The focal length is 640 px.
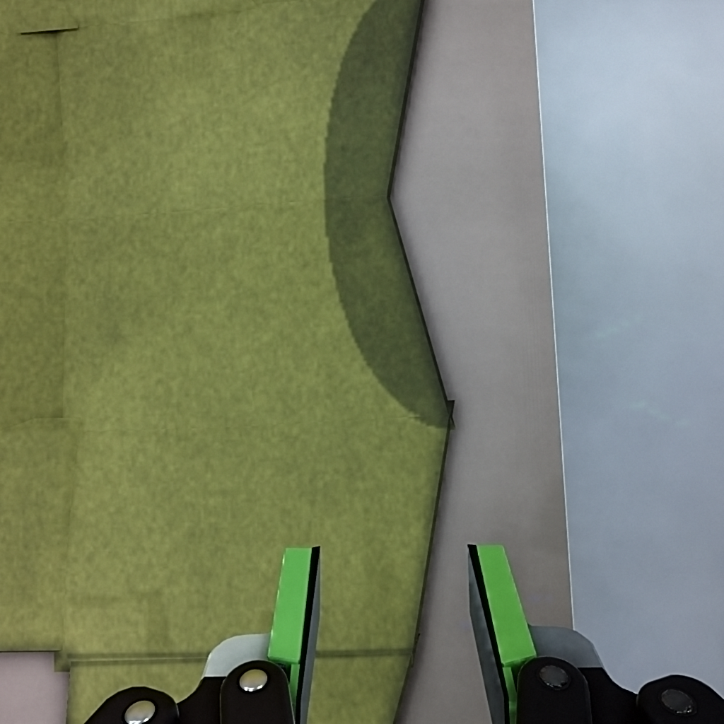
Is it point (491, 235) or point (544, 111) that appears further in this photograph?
point (544, 111)

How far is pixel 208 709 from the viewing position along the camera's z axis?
11.4cm

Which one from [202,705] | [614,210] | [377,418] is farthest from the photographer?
[614,210]

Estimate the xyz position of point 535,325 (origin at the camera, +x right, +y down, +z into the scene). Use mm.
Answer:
(63, -13, 233)

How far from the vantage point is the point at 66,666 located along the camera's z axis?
0.235 meters

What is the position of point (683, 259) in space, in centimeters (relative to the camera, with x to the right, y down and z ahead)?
(54.8, -17.4, 109.6)

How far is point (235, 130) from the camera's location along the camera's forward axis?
0.803 feet

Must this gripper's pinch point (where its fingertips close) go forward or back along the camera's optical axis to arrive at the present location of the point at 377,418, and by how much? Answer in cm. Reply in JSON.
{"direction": "forward", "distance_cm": 7.1}

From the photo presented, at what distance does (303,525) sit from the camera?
23.0cm

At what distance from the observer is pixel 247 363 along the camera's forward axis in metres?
0.237

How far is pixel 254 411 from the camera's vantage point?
23.5cm

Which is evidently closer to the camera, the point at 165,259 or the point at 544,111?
the point at 165,259

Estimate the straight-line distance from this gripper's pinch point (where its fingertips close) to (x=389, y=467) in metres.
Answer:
0.071

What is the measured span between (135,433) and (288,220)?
0.320ft

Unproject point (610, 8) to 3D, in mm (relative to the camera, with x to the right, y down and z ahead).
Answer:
(443, -629, 1145)

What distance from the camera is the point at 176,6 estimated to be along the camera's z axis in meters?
0.248

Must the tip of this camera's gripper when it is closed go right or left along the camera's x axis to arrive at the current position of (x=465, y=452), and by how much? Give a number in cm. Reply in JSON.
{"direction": "right", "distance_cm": 2.9}

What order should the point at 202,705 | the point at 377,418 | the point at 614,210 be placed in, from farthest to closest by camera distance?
the point at 614,210
the point at 377,418
the point at 202,705

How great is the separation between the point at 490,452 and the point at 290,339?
83mm

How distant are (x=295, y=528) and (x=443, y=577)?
5.6cm

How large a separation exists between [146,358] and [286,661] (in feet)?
0.491

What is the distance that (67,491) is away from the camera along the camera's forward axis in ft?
0.783

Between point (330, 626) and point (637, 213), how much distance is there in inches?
42.03

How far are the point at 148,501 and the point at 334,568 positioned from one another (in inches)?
2.85

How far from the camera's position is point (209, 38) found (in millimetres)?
248

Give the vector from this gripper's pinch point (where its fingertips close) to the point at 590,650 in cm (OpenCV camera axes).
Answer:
(3.6, 0.1, -3.6)
